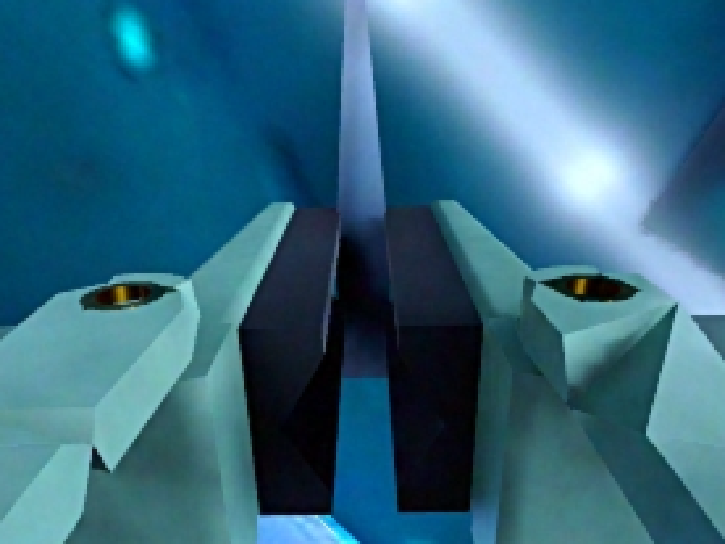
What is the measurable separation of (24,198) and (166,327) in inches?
4.84

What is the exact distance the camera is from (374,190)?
0.313 ft

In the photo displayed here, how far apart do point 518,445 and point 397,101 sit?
10.4 cm

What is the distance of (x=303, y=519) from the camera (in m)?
0.17

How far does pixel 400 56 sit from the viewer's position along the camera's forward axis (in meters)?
0.13

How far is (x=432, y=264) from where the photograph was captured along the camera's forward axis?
2.76 inches

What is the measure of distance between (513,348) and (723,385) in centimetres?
1.5

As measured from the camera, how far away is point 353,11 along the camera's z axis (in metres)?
0.09

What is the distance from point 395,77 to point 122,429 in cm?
11.5

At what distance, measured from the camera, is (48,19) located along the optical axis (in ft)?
0.43

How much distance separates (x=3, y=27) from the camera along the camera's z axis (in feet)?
0.43

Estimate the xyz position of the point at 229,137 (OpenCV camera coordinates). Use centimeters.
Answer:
(-2.9, -2.8, 13.8)

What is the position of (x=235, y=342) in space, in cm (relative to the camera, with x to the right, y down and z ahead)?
(-1.1, 0.6, 5.2)

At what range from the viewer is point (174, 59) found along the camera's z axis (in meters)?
0.13

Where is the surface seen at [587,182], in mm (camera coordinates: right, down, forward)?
(52, -19, 140)

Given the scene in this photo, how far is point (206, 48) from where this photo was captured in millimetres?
132
